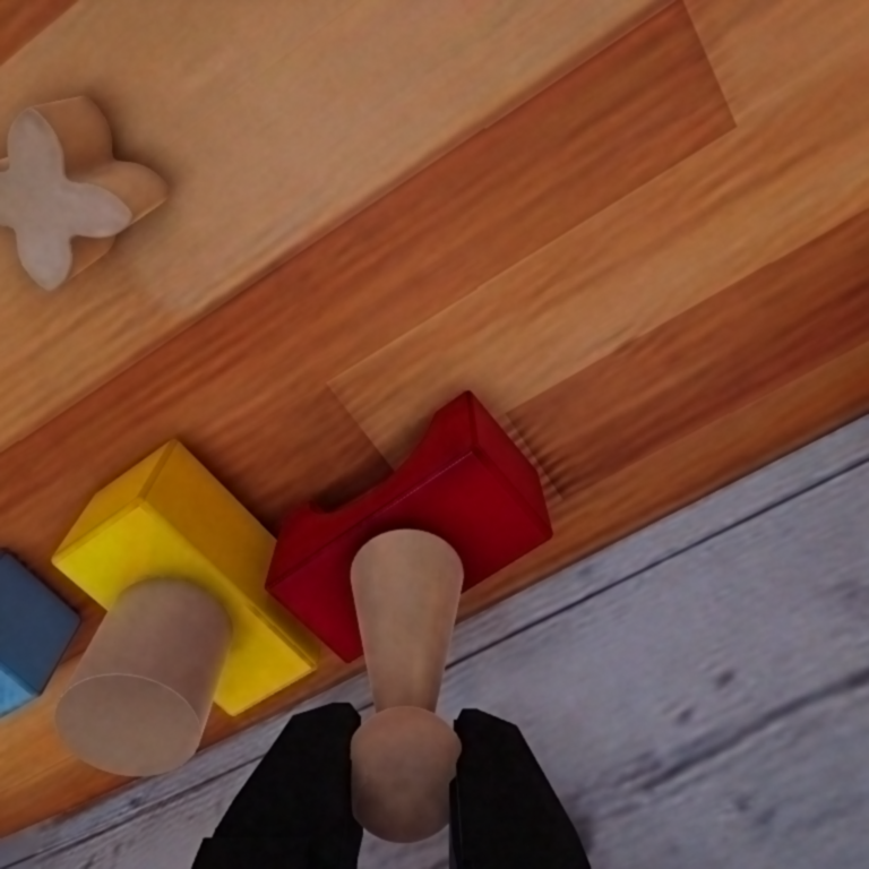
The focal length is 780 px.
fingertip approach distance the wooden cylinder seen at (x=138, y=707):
0.7 in.
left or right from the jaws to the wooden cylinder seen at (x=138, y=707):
Left.
